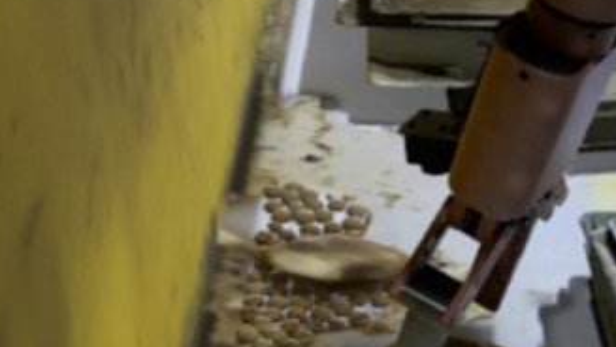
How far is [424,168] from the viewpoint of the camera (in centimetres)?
100.9

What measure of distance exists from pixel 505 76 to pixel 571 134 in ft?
0.201

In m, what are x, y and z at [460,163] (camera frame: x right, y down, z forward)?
(0.069, -0.005, 0.959)

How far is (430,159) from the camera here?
1.000 m

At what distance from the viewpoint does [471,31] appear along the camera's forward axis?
1.336m

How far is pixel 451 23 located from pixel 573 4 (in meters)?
0.371

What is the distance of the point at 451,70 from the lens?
1.326 meters

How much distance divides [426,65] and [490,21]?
62mm

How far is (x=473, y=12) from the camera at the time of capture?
4.222 ft

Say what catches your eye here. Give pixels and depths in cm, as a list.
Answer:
- mottled tan disc (356, 263): 113.2 cm

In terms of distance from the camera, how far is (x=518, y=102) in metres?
0.926

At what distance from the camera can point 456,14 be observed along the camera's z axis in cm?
128.7

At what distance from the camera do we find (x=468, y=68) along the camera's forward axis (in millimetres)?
1329

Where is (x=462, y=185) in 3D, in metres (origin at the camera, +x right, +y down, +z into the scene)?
(0.070, 0.006, 0.960)

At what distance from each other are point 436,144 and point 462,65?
34.5cm
